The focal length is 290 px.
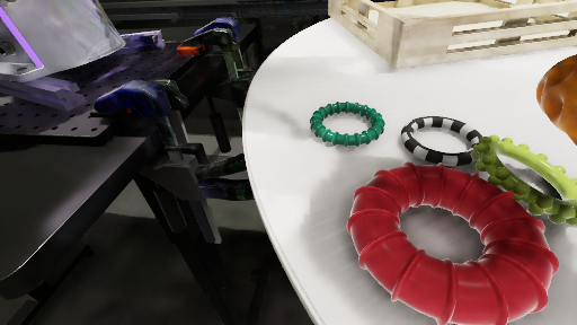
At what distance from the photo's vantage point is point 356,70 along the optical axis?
350mm

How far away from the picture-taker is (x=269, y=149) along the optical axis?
23.8 cm

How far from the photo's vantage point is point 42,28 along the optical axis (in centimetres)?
34.7

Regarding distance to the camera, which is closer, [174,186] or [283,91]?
[283,91]

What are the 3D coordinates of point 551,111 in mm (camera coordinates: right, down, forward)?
(87, -17, 94)

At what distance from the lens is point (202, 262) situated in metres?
0.688

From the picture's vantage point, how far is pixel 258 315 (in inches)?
42.10

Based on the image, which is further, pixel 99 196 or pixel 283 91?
pixel 283 91

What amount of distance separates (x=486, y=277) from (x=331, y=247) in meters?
0.073

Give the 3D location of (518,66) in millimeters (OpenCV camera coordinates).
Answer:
(269, -112, 334)

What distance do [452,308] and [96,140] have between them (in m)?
0.327

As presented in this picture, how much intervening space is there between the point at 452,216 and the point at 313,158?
10.1 centimetres

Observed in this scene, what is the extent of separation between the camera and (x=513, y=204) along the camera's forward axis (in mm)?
147

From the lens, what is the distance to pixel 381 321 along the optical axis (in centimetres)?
13.2

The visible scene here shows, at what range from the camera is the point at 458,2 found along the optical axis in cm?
56.6

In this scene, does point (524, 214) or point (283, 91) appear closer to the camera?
point (524, 214)

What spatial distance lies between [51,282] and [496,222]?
1661 mm
